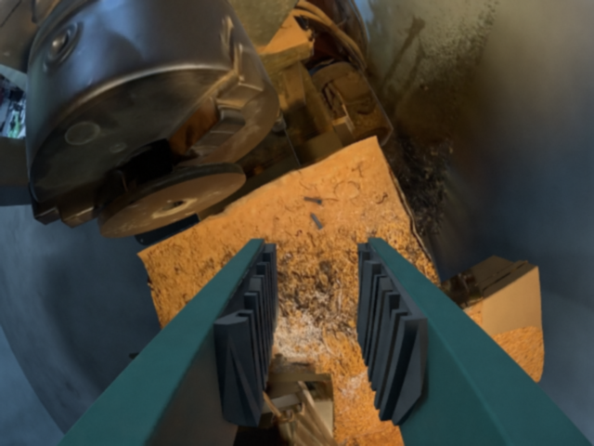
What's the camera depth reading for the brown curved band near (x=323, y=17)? 50.0 centimeters
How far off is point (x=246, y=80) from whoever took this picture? 14.6 centimeters
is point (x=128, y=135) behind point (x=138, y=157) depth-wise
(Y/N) N
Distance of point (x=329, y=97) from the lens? 87.6 centimeters
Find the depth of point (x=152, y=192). 15.0 centimeters
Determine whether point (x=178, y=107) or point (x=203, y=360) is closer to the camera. point (x=203, y=360)
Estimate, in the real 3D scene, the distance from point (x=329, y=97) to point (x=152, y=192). 86.2 centimeters
